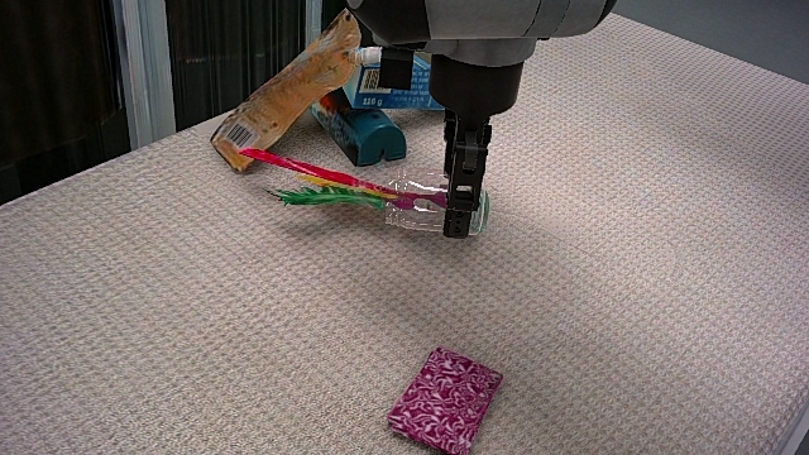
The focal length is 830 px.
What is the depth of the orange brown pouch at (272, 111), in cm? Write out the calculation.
True size ~ 18.7 cm
Edges: (223, 157), (360, 32)
Apparent size = sqrt((360 - 223)**2 + (157 - 32)**2) = 185 px
Depth = focal length * true size / apparent size = 830 * 18.7 / 185 = 83.9 cm
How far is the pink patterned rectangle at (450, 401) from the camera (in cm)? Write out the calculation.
True size ~ 5.6 cm
Edges: (414, 379), (479, 418)
Apparent size = sqrt((479 - 414)**2 + (418 - 379)**2) = 76 px
Depth = focal length * true size / apparent size = 830 * 5.6 / 76 = 61.2 cm
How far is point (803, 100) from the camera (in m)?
1.073
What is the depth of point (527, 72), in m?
1.060
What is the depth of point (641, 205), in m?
0.849
